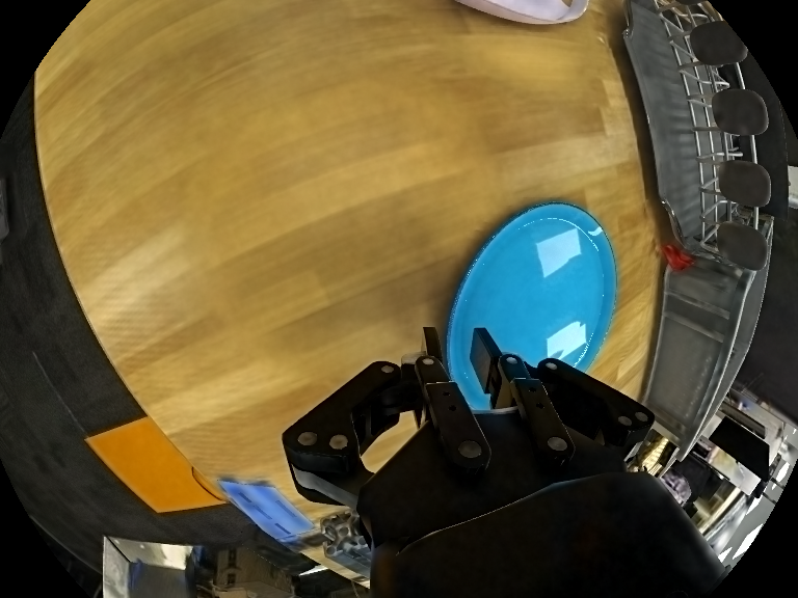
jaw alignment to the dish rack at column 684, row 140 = right by 29.1 centimeters / up by 19.0 centimeters
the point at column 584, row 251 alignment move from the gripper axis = right by 11.8 centimeters / up by 5.0 centimeters
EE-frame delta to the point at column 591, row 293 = right by 13.6 centimeters / up by 1.4 centimeters / forward by 5.7 centimeters
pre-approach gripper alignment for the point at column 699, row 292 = right by 30.8 centimeters / up by 1.9 centimeters
